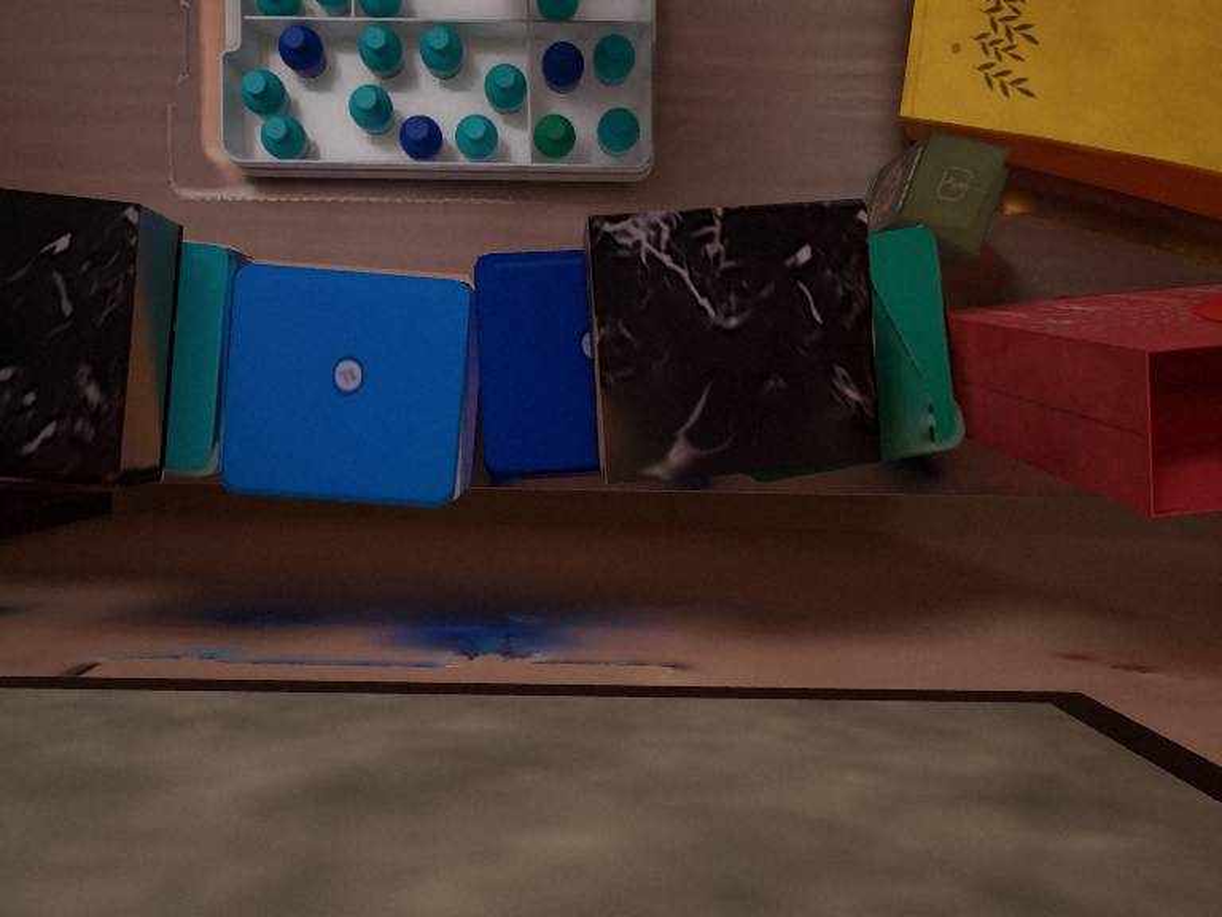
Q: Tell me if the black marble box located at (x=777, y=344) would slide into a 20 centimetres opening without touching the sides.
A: yes
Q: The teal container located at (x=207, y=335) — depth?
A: 56.3 centimetres
